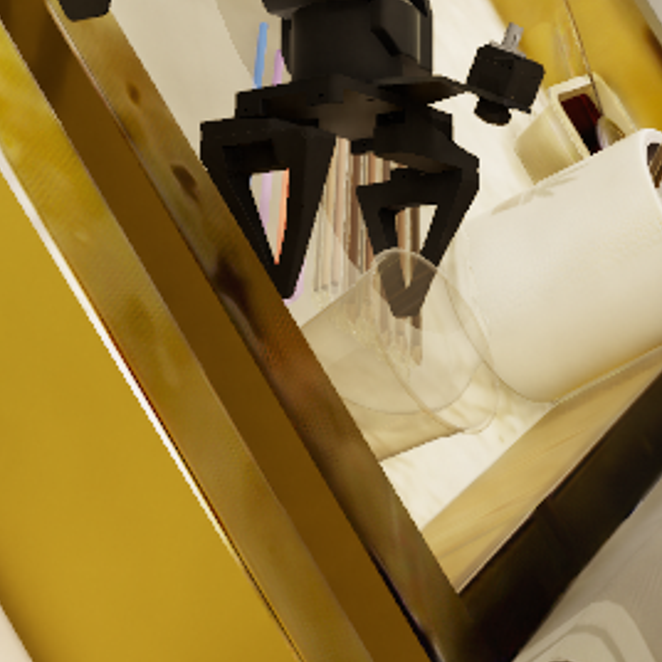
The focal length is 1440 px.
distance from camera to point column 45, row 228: 50.7 cm
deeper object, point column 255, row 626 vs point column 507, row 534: point column 507, row 534
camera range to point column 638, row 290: 91.4 cm
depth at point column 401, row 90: 68.0 cm
